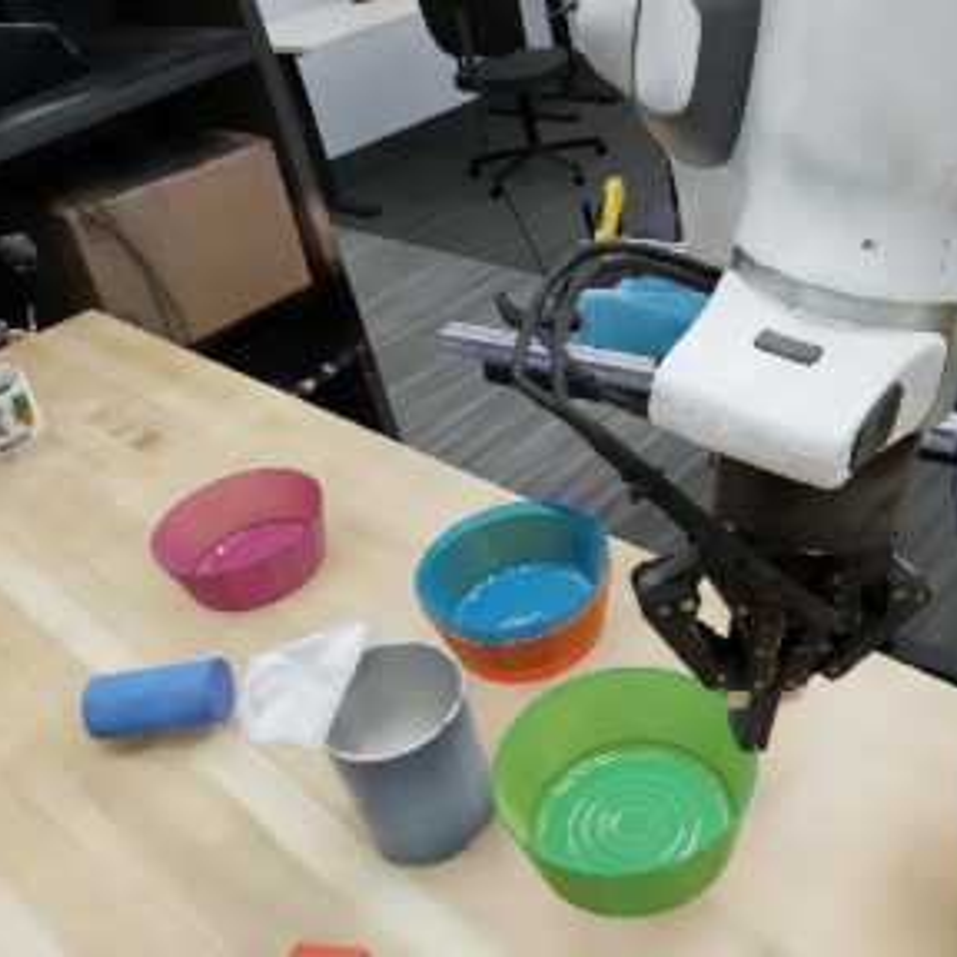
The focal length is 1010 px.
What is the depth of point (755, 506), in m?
0.362
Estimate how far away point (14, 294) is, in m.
1.751
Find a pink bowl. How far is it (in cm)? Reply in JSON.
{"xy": [220, 530], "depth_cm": 75.3}
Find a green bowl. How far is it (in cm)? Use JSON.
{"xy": [652, 819], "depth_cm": 47.1}
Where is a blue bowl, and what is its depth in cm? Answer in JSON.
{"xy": [546, 556], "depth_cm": 66.8}
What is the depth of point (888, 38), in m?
0.272
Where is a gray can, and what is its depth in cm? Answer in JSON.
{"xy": [410, 729], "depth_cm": 55.6}
